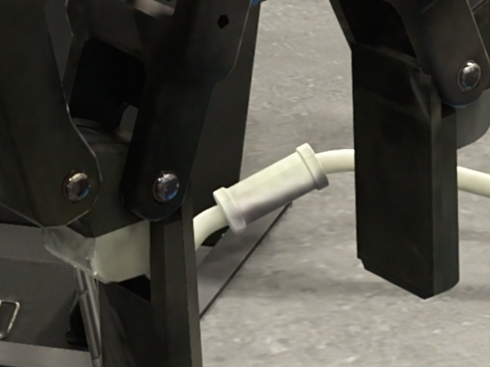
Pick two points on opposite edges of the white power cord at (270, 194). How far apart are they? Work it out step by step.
Physical size ≈ 1.3 cm
Edge pixels: (259, 172), (278, 208)
Apparent size = √((278 - 259)² + (208 - 172)²) = 41 px
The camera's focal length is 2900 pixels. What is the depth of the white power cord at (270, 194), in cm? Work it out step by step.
Distance = focal length · physical size / apparent size = 2900 · 1.3 / 41 = 92.0 cm
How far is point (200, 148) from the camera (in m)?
0.96
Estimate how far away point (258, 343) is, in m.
0.87
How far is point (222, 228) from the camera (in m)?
0.96
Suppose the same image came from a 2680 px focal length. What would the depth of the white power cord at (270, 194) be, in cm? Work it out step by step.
Distance = focal length · physical size / apparent size = 2680 · 1.3 / 41 = 85.0 cm
